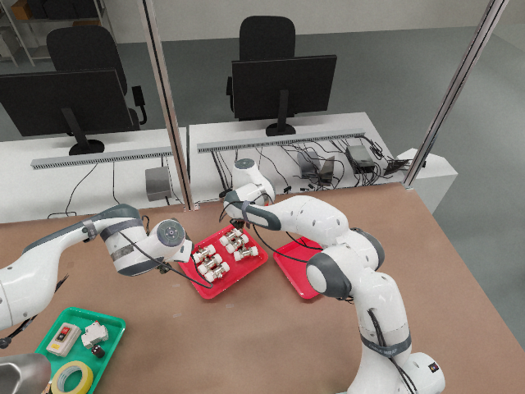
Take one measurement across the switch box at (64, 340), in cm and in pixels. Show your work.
Actual size ≈ 7.2 cm
Edge pixels: (55, 334), (72, 345)
Size in pixels = √((72 - 55)² + (345 - 334)²) = 20 px
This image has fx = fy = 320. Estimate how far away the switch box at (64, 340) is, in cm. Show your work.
Depth = focal length · actual size / size in pixels = 320 · 7.2 / 20 = 115.2 cm
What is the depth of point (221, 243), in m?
1.487
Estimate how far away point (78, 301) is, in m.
1.284
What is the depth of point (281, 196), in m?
1.702
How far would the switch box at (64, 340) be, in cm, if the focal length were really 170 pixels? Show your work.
Depth = focal length · actual size / size in pixels = 170 · 7.2 / 20 = 61.2 cm
